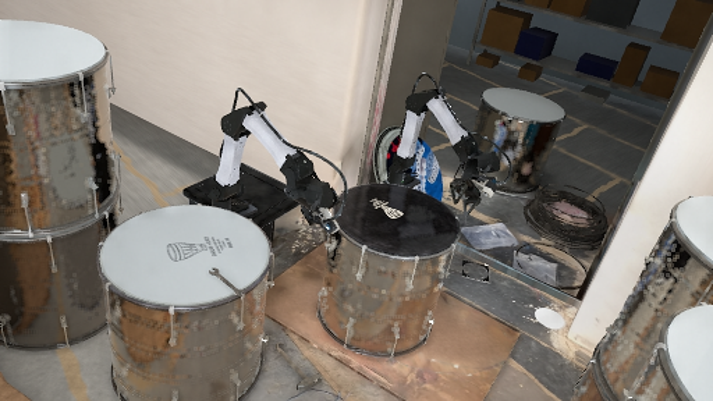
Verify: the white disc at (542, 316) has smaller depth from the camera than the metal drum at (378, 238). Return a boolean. false
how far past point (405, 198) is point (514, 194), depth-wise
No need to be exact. around 111 cm
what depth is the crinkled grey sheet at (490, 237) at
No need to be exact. around 260 cm
